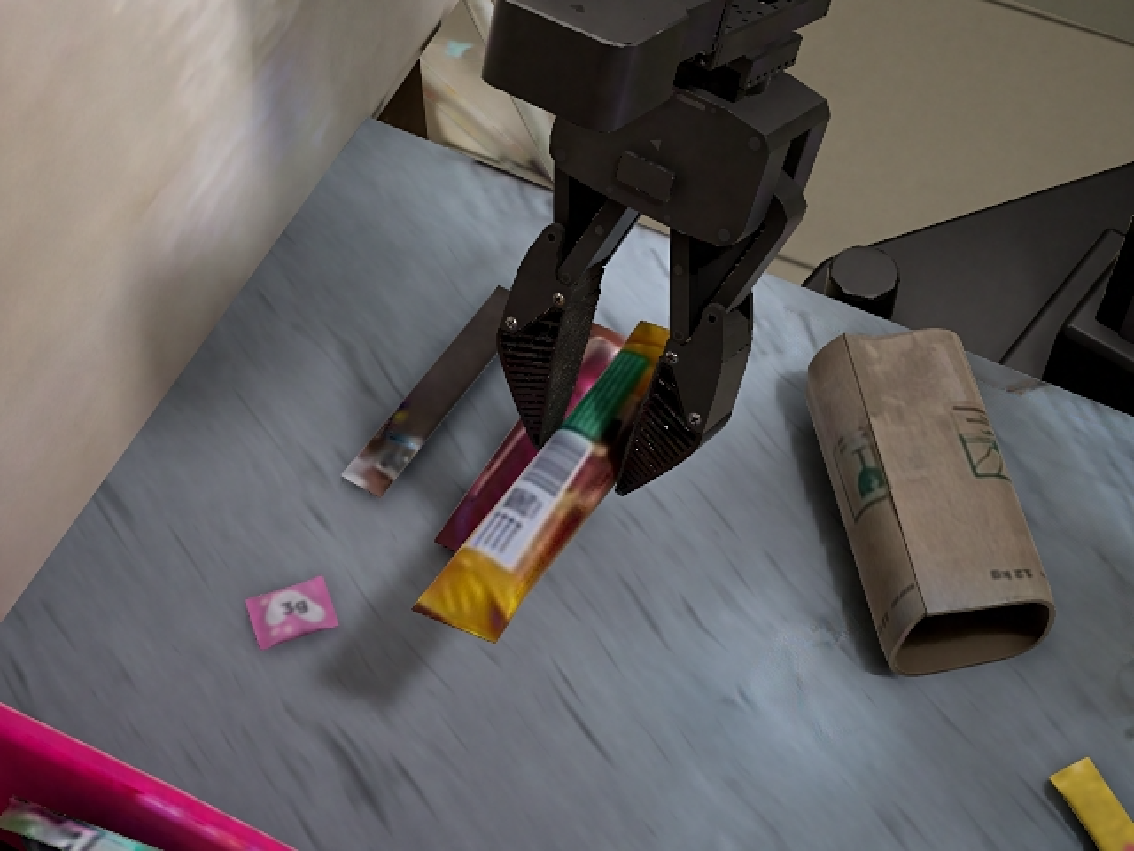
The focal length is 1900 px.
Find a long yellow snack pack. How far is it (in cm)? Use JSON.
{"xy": [1115, 832], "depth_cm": 74.7}
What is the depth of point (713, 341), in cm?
68.3
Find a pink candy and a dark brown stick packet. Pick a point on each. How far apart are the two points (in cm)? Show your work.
Pink candy: pixel (302, 617), depth ≈ 81.2 cm
Dark brown stick packet: pixel (411, 422), depth ≈ 86.3 cm
Offset across the image ≈ 9.3 cm
Depth offset = 86.3 - 81.2 = 5.1 cm
Straight-line distance = √(offset across the image² + depth offset²) = √(9.3² + 5.1²) = 10.6 cm
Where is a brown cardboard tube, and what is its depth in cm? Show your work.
Location: (897, 515)
Edges: (879, 335), (980, 664)
Size in pixels = √((980 - 879)² + (664 - 335)²) = 344 px
True size ≈ 14.8 cm
Distance = focal length · true size / size in pixels = 1900 · 14.8 / 344 = 81.7 cm
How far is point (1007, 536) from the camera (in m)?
0.775
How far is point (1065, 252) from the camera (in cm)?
148.7
